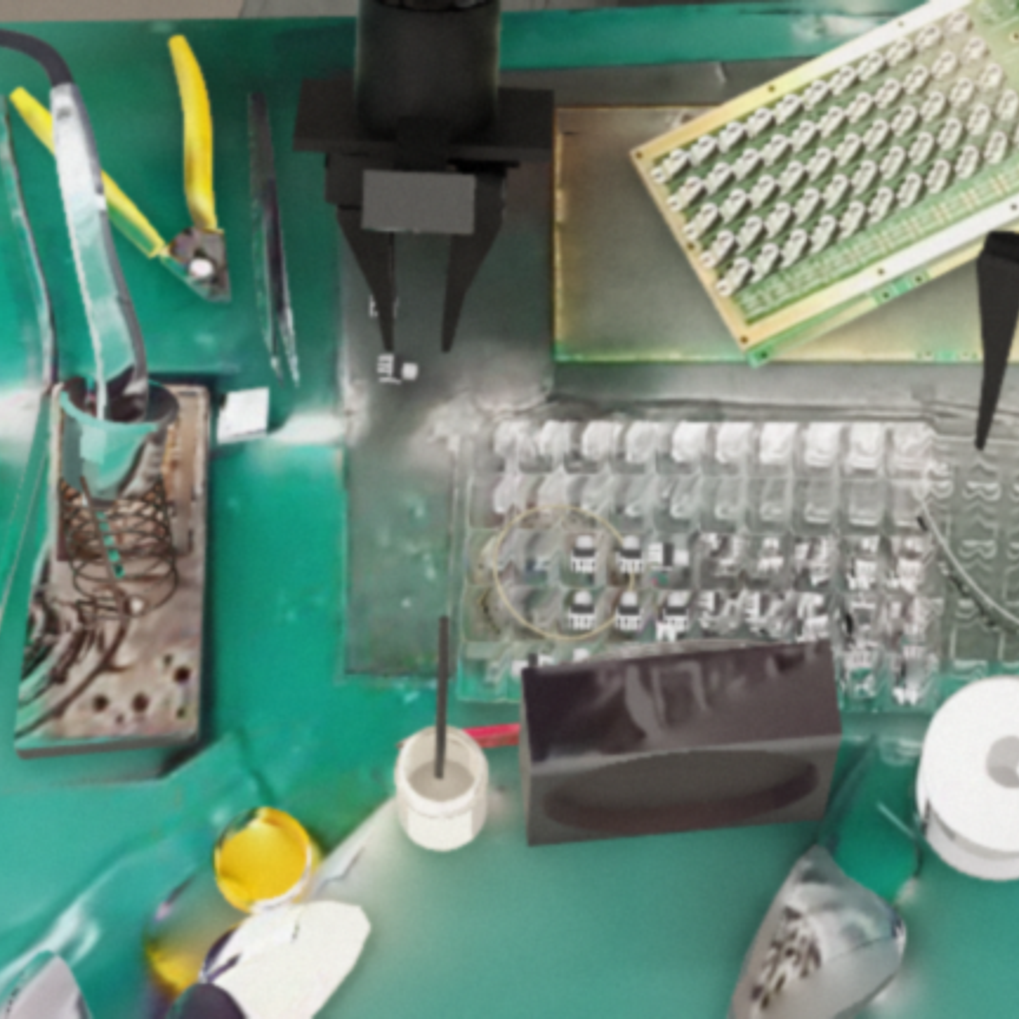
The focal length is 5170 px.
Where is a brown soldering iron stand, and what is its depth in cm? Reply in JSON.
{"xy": [88, 699], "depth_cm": 209.1}
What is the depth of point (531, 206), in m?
2.176
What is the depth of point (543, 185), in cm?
218.0
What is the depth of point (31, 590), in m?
2.107
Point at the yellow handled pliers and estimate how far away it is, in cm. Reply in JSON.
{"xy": [196, 265], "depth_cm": 216.2}
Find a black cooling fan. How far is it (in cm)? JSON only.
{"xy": [623, 727], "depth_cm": 197.8}
